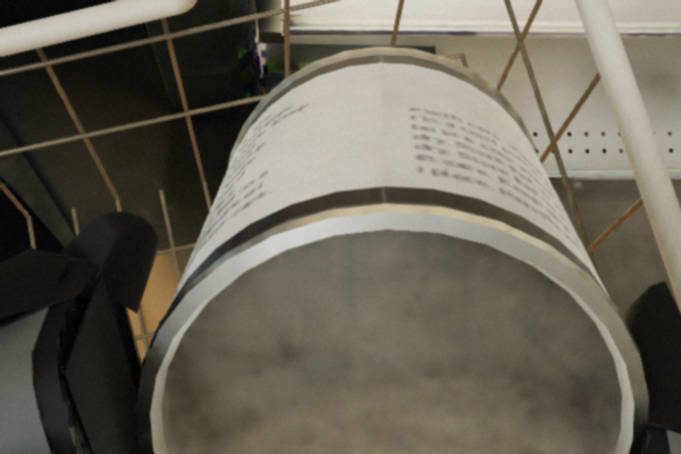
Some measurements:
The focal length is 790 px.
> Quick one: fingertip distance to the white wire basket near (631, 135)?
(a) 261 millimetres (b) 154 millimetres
b
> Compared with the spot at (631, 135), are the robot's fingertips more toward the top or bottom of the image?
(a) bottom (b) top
a
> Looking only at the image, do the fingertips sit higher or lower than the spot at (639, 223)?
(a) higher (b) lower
b
